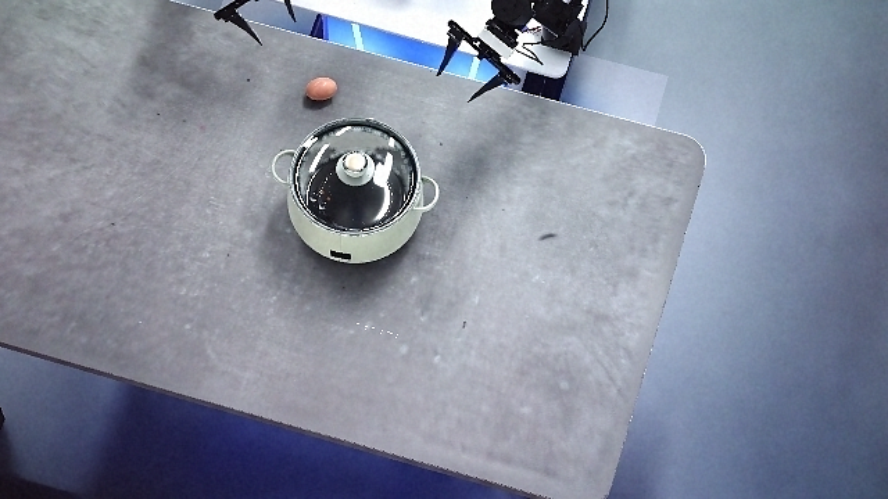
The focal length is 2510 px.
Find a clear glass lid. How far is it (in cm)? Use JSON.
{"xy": [328, 172], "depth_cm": 450.0}
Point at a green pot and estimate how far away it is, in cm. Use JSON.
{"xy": [339, 251], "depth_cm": 453.3}
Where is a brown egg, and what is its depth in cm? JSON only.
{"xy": [314, 90], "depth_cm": 470.9}
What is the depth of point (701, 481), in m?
5.234
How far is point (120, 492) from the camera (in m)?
5.198
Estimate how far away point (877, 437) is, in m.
5.283
